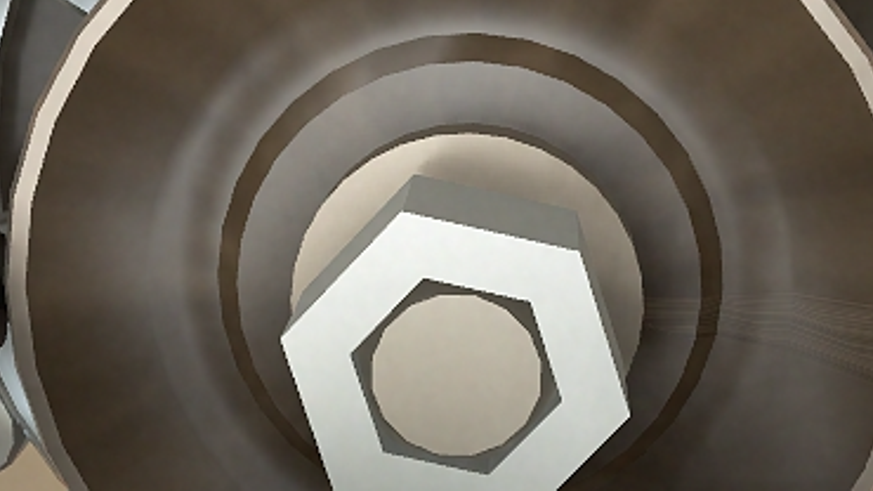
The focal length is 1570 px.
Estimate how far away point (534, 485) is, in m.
0.111
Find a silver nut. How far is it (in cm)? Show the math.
Location: (333, 393)
Opposite edges: (283, 332), (612, 332)
Apparent span = 612 - 283 = 329 px
Real span ~ 2.3 cm
Depth = focal length * real span / apparent span = 1570 * 2.3 / 329 = 11.0 cm
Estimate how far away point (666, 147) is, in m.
0.127
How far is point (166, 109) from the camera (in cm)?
12.7
